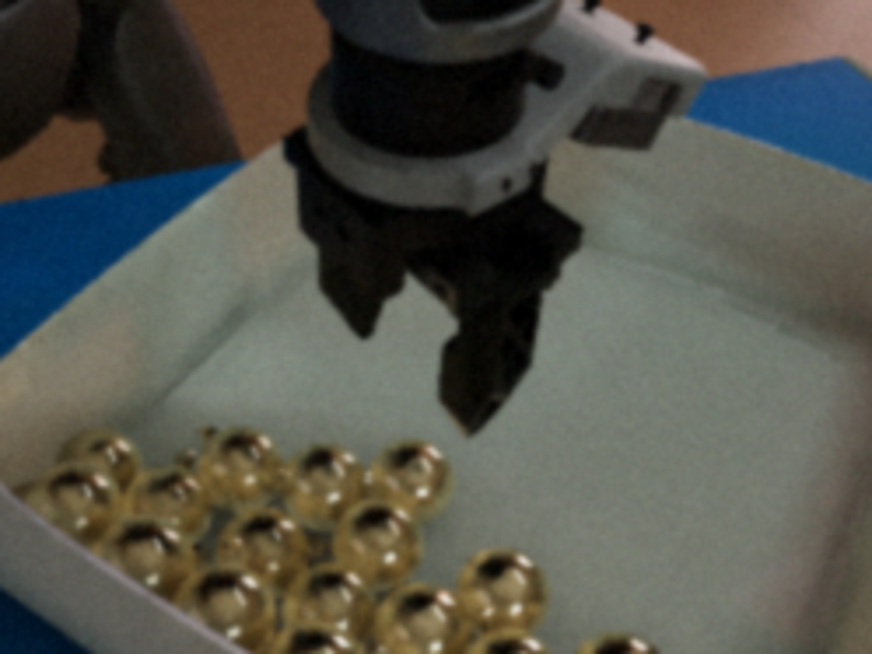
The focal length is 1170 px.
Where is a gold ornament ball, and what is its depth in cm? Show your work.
Position in the image: (428, 470)
Endpoints: (375, 457), (451, 495)
Span in pixels = sqrt((451 - 375)^2 + (495 - 457)^2) = 85 px
Actual span: about 3.0 cm
Depth = focal length * actual span / span in pixels = 1170 * 3.0 / 85 = 41.3 cm
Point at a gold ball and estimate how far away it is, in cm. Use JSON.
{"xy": [495, 592], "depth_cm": 37.1}
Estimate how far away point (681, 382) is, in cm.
47.7
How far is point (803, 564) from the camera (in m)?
0.414
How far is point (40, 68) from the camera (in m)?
0.720
